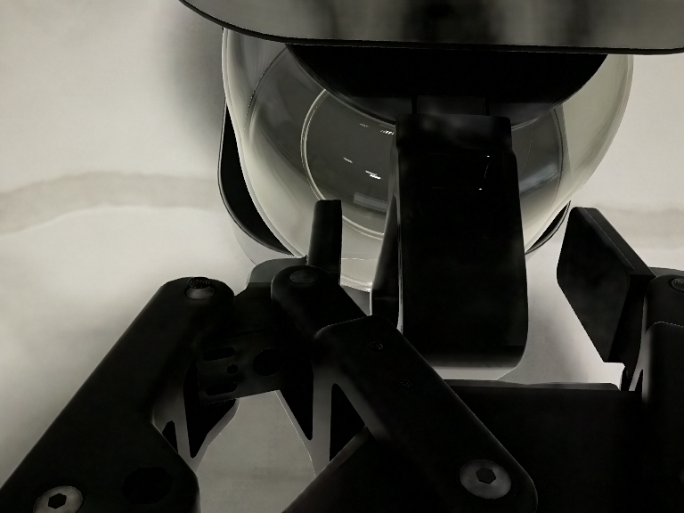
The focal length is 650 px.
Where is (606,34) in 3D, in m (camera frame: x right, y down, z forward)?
(0.049, -0.041, 0.119)

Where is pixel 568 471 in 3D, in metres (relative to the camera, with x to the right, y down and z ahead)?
(0.029, 0.028, 0.083)

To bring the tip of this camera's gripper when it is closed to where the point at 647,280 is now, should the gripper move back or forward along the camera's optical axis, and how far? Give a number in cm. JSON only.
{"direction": "back", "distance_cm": 4.1}

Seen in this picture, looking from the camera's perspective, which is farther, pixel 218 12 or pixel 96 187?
pixel 96 187

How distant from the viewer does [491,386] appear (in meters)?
0.10

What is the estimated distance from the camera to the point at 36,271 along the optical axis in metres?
0.28

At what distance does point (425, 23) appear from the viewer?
0.385ft

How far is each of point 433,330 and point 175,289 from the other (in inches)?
2.02

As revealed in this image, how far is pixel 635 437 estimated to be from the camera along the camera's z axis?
0.09 m

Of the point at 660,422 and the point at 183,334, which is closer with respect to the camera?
the point at 660,422

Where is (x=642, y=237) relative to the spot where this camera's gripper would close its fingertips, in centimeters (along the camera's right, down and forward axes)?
(11.2, -0.2, 13.0)

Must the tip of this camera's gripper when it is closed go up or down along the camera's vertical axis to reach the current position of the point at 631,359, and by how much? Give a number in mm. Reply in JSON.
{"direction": "down", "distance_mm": 28}

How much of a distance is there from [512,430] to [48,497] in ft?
0.20

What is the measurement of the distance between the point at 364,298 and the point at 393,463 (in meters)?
0.20

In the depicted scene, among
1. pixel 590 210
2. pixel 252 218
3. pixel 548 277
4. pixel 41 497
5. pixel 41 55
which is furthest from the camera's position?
pixel 41 55

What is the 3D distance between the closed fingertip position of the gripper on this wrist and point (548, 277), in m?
0.14

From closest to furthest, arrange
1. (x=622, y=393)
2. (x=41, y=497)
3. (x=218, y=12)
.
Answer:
(x=41, y=497), (x=622, y=393), (x=218, y=12)

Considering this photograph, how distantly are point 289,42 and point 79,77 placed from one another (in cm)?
23.5

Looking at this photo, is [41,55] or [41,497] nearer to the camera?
[41,497]

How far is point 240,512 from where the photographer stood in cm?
25.5

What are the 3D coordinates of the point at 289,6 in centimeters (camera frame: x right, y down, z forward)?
(-0.9, -4.4, 11.4)

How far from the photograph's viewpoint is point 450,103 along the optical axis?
154 millimetres

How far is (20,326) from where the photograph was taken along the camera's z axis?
0.28 m

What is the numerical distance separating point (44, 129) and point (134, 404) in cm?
26.1

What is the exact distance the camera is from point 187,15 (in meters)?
0.33

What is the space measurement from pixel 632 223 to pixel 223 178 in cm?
19.0

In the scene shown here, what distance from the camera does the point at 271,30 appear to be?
12.1 cm
